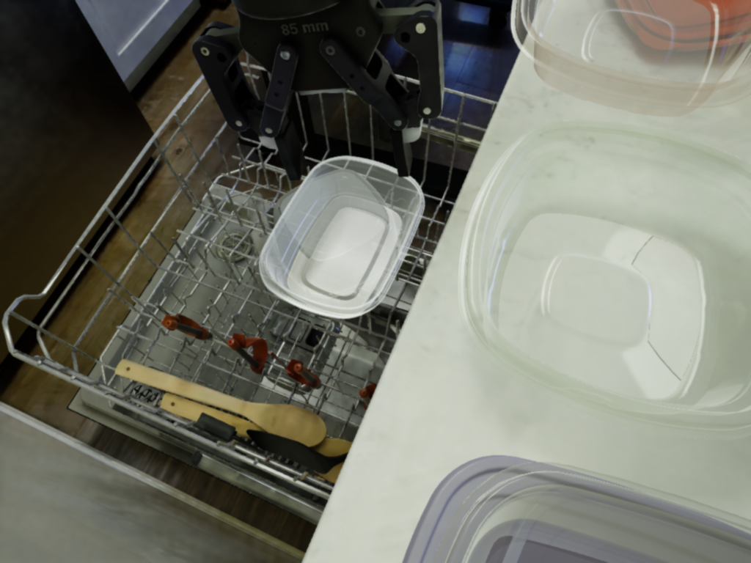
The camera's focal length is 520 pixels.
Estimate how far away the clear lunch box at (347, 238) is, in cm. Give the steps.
Real span ≈ 15.9 cm
Edge pixels: (286, 207), (401, 265)
Span in the image = √((401 − 286)² + (265 − 207)²) = 129 px
Depth = focal length × real span / span in the image = 520 × 15.9 / 129 = 64.1 cm
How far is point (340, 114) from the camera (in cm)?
159.9
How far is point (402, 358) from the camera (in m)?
0.31
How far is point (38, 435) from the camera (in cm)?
103.2
